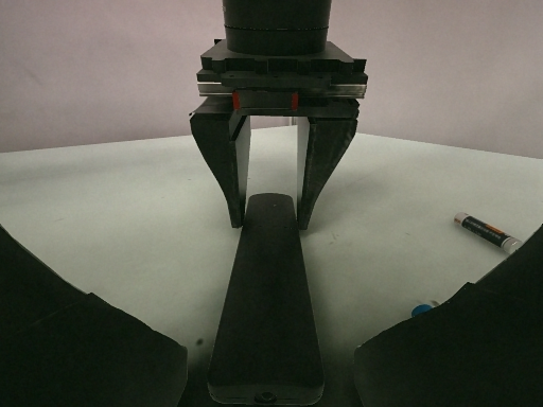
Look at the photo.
1. how much further is the black battery near (501, 241) than the black remote control near (282, 319) from the cam
Report lengths in mm. Number only.
65
2. distance camera the spot at pixel (531, 334)
Report lengths in mm. Number only.
31
3. What's the depth of the spot at pixel (369, 388) in this frame? Report lengths in mm. Number only.
72
4. I need to know: is the spot at pixel (160, 369) over 95 millimetres from the camera? Yes or no?
No
5. Which of the spot at pixel (483, 344) or the spot at pixel (249, 320) is the shorter distance from the camera?
spot at pixel (483, 344)
6. Which one is closer to the lens, the spot at pixel (300, 225) or the spot at pixel (17, 287), in this image?
spot at pixel (17, 287)
